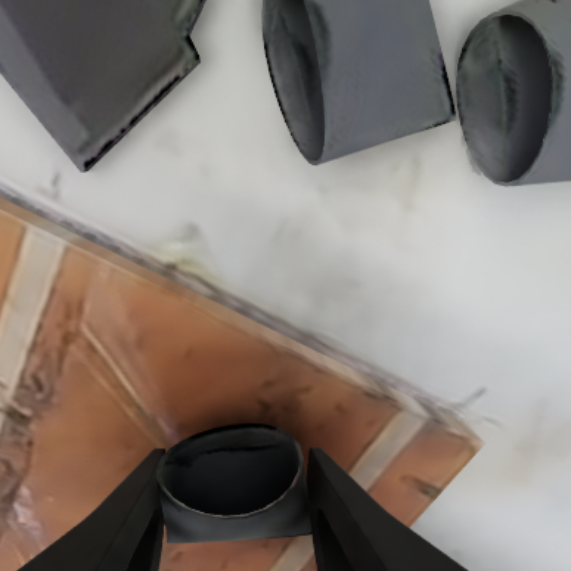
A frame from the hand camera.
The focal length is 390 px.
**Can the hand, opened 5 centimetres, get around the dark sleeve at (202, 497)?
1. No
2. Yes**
2

